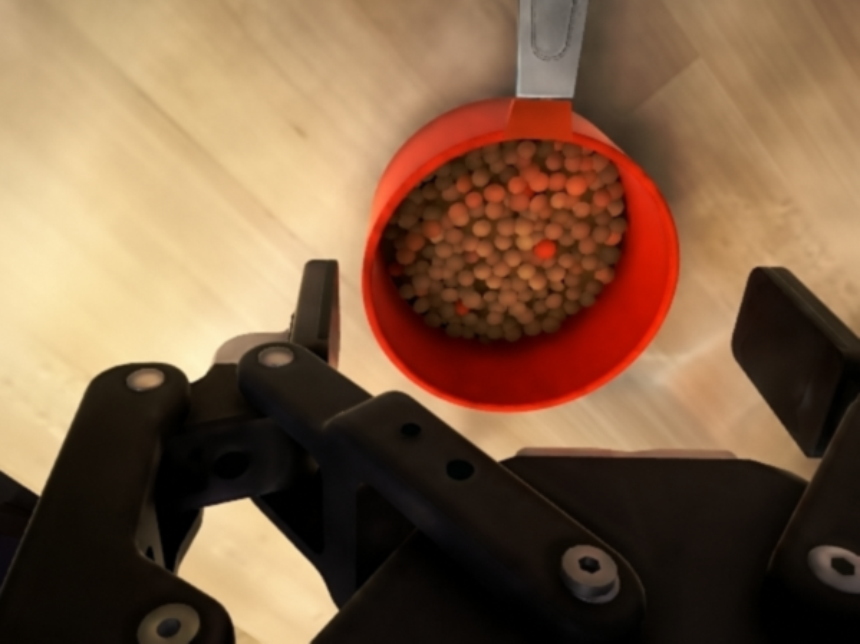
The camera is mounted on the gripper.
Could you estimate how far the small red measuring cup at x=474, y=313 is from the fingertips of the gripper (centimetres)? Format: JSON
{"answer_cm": 4.0}

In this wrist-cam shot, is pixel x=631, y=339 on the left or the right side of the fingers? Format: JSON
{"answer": "right"}

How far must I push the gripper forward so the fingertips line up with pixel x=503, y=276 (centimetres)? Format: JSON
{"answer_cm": 2.8}

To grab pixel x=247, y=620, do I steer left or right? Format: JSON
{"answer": "left"}

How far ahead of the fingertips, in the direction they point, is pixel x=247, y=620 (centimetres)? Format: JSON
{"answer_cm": 3.4}

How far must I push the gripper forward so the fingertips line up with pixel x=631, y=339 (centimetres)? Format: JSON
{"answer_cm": 0.5}

